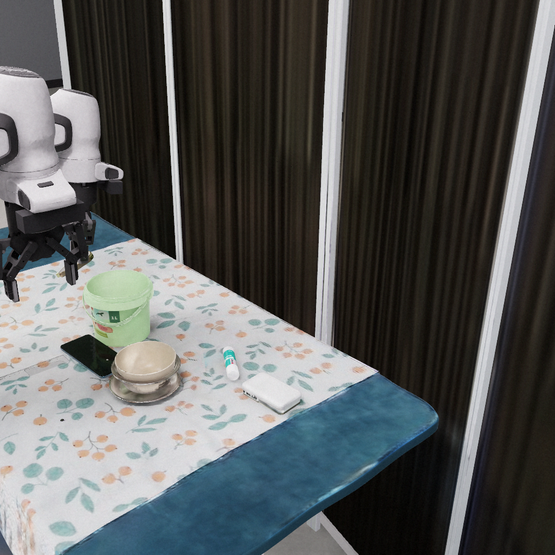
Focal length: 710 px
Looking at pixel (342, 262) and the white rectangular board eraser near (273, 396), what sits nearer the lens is the white rectangular board eraser near (273, 396).
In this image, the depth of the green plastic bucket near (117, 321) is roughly 1.5 m.
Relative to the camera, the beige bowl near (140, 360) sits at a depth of 1.4 m.
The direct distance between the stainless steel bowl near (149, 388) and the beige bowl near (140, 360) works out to 0.1 m.
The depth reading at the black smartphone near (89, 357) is 1.5 m.
